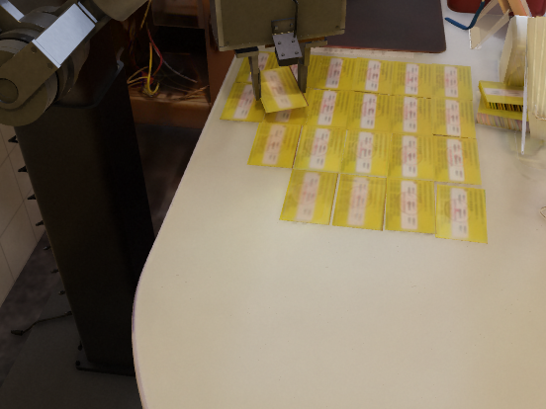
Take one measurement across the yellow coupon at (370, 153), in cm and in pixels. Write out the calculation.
True size ≈ 5.4 cm
Edges: (344, 151), (389, 156)
Apparent size = √((389 - 344)² + (156 - 151)²) = 45 px
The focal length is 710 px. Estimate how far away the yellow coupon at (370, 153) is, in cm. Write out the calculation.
Distance = focal length × true size / apparent size = 710 × 5.4 / 45 = 85.2 cm
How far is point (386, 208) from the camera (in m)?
0.770
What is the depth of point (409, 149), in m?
0.854
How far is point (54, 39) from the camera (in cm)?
65.1
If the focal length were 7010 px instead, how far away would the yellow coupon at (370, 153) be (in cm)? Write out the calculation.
Distance = focal length × true size / apparent size = 7010 × 5.4 / 45 = 841.2 cm
